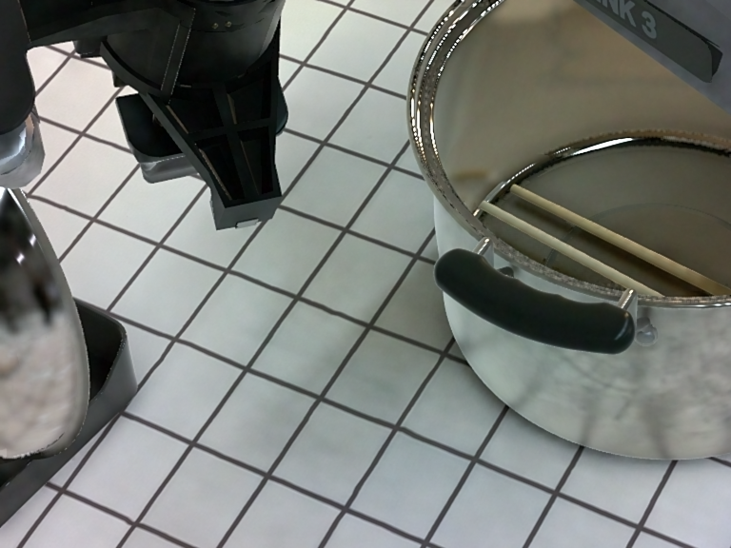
1. how far behind pixel [259, 24], depth-wise, is pixel [424, 459] in cm?
About 26.5 cm.
2. Please tell me whether pixel [258, 73] or the wooden chopstick seen at [672, 268] is farther from the camera.
The wooden chopstick seen at [672, 268].
3. Which is nearest the camera out of pixel [629, 425] and pixel [352, 45]?
Pixel [629, 425].
4. depth of pixel [312, 342]
I need it in cm.
About 90.9 cm.
